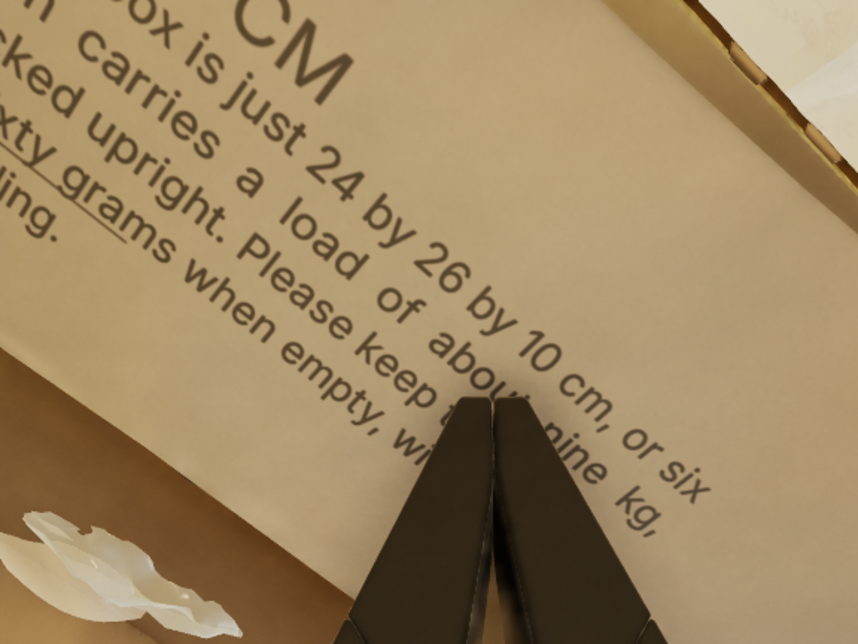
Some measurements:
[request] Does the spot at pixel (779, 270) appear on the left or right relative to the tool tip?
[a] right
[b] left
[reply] [a] right
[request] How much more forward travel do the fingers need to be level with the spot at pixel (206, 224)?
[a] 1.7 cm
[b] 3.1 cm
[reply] [a] 1.7 cm
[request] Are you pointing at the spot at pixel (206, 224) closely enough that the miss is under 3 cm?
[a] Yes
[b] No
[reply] [b] No
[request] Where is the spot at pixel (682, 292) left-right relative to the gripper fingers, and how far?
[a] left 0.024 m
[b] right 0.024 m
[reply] [b] right 0.024 m
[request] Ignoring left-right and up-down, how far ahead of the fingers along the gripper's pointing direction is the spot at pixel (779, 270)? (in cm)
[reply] 1.0 cm
